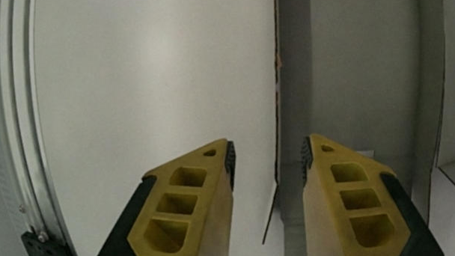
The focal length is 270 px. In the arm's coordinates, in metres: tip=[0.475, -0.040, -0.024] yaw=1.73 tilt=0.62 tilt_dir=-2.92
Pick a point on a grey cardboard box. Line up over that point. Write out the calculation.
Grey cardboard box: pixel (411, 9)
Going straight down, the gripper lands at: (273, 107)
Error right in the picture ≈ 0.094 m
Error up in the picture ≈ 0.067 m
Picture right, in the arm's axes = (cos(yaw), sin(yaw)) = (cos(1.73), sin(1.73)) = (-0.159, 0.987)
Picture up, in the arm's axes = (-sin(yaw), cos(yaw)) = (-0.987, -0.159)
Move = error right × picture right + error up × picture up = 0.094 × (-0.159, 0.987) + 0.067 × (-0.987, -0.159) = (-0.081, 0.082) m
New position = tip + move = (0.475, -0.040) + (-0.081, 0.082) = (0.394, 0.042) m
Length of the move = √((-0.081)² + 0.082²) = 0.115 m
Lined up before moving (within 0.02 m)? 0.115 ≥ 0.02, so no
